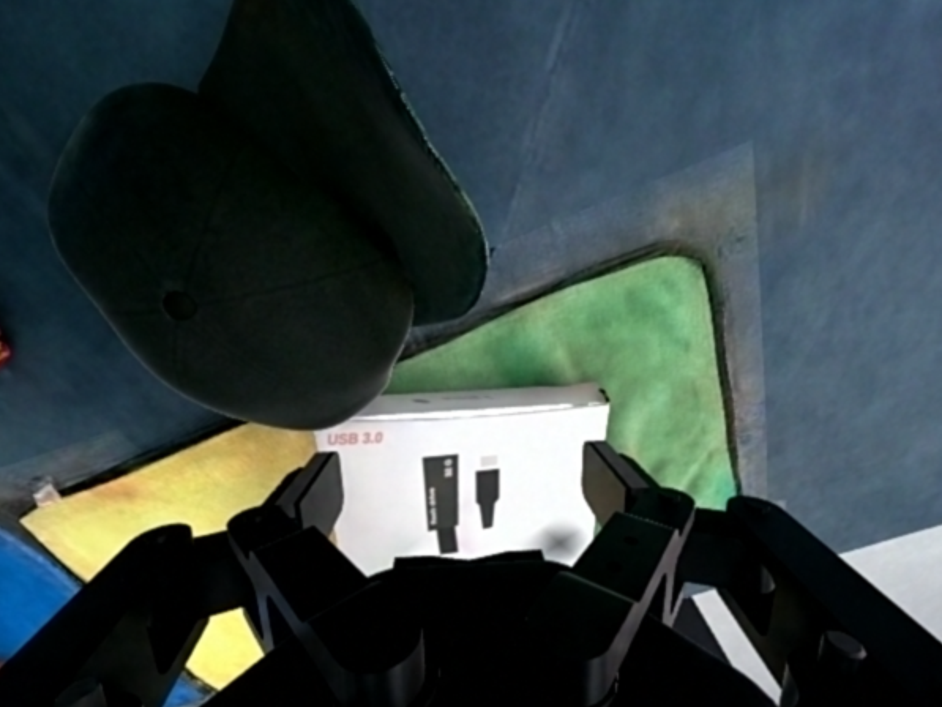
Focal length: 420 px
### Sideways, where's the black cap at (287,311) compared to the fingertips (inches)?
left 3.0 inches

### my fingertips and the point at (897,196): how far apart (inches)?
13.3 inches

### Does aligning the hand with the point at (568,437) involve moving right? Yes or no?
yes

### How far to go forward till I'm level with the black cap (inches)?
2.0 inches

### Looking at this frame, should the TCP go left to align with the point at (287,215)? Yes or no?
yes

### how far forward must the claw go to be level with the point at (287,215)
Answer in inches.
2.4 inches

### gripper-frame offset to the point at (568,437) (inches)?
right 3.1 inches; down 1.7 inches; forward 5.1 inches

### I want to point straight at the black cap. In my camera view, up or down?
up

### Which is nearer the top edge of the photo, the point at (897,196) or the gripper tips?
the point at (897,196)

